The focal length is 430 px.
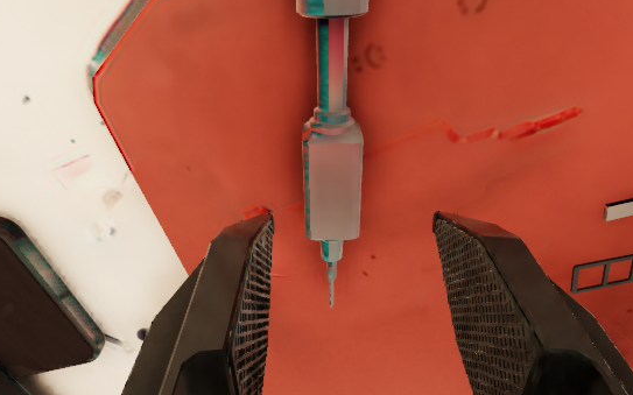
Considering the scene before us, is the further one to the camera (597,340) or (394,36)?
(394,36)

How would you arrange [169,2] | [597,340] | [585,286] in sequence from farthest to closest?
[585,286] → [169,2] → [597,340]

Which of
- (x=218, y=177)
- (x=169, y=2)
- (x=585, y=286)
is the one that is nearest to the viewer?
(x=169, y=2)

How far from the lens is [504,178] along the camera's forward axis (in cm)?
14.2

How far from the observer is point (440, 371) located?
0.190 meters

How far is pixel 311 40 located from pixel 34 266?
12.5cm

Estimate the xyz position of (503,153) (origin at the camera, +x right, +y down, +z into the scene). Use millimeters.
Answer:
(59, -14, 137)

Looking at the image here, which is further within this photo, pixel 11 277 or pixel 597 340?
pixel 11 277

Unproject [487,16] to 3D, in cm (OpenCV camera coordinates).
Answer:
(4.6, -4.9, 11.7)

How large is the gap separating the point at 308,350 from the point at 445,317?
0.059 meters

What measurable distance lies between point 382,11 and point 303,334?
0.126 metres

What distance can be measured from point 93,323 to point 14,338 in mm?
30

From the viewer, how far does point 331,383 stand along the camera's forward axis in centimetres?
19.4

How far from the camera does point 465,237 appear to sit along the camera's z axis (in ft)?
0.271

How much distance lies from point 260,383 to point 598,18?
126 millimetres

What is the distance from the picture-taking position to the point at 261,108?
0.130 meters

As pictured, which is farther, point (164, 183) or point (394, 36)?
point (164, 183)

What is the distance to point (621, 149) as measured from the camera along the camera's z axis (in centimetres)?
13.7

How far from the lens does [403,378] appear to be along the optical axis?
19.2 centimetres

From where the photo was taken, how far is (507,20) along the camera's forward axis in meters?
0.118

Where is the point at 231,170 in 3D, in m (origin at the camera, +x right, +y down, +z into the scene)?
(-0.028, -0.009, 0.140)

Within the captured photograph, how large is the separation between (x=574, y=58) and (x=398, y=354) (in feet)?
0.424

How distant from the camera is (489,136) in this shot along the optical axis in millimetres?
135
